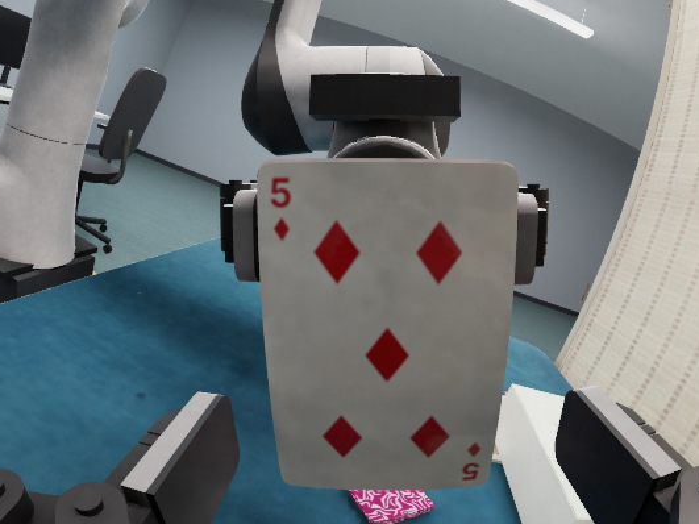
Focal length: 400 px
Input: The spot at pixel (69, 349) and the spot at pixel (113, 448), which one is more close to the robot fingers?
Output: spot at pixel (113, 448)
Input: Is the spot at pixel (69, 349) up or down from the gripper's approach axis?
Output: down
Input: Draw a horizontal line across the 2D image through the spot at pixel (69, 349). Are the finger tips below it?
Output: yes
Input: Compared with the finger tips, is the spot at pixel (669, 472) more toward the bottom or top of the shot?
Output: bottom
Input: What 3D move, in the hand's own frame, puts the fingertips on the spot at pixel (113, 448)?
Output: left by 6.9 inches, down by 4.3 inches and forward by 3.4 inches
